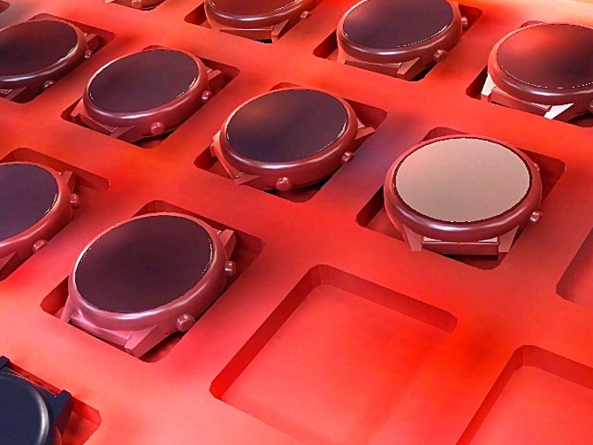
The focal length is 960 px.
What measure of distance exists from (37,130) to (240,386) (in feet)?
0.493

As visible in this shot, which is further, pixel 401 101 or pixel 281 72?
pixel 281 72

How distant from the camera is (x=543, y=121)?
0.337 m

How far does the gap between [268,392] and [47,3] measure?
0.253 m

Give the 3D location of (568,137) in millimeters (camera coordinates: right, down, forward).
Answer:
(93, -29, 329)

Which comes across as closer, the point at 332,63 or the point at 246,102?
the point at 246,102

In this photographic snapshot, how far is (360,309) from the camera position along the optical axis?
293 mm

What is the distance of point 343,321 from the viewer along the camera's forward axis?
11.42 inches

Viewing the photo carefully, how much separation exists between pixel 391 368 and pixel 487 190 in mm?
68

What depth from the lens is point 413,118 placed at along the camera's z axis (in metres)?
0.347

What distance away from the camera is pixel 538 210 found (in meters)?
0.304

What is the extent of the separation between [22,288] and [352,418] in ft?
0.378

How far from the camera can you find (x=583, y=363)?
25.8 cm

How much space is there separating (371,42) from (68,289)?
0.157 metres

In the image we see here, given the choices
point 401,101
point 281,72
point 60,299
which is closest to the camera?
point 60,299

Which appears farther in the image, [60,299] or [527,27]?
[527,27]

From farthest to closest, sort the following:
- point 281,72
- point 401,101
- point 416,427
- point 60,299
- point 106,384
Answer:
point 281,72
point 401,101
point 60,299
point 106,384
point 416,427

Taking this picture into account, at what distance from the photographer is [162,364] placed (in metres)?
0.274

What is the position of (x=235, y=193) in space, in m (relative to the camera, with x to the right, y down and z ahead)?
(-0.021, -0.010, 0.327)

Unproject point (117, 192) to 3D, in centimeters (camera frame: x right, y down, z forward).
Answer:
(-6.3, -1.1, 33.5)

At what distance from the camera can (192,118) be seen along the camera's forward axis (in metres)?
0.363

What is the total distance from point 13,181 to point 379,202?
0.129 m

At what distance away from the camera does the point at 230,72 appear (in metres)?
0.390
